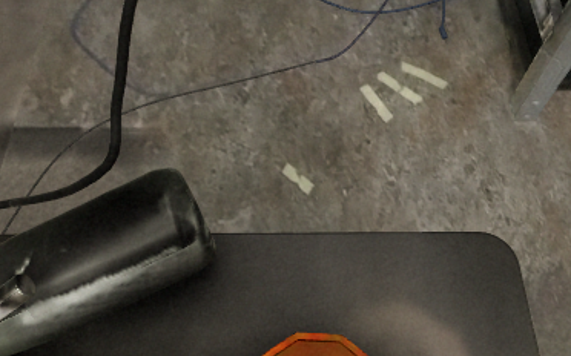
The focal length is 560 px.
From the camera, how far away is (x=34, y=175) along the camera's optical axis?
1.143m

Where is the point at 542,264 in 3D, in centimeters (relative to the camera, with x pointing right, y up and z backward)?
(48.5, -16.3, -105.4)

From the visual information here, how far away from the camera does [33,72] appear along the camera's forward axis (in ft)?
4.149

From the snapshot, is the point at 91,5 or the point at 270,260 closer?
the point at 270,260

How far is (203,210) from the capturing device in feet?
3.628

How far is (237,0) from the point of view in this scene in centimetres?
137.1

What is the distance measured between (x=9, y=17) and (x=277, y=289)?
1.331 m

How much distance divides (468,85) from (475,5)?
0.256m

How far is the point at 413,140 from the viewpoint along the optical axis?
118.1 cm

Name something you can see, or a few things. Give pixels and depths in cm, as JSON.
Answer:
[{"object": "dark cylinder", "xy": [138, 223], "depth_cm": 23.6}]

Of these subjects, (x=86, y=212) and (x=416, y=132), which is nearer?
(x=86, y=212)

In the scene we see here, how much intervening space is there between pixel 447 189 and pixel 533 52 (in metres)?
0.419

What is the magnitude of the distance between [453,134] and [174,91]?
0.619 metres

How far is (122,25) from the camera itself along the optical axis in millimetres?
213

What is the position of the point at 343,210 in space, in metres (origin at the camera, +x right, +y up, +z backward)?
(0.114, -0.064, -1.106)

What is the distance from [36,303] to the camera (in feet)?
0.750

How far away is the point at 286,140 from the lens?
1181 millimetres

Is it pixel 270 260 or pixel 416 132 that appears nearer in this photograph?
pixel 270 260
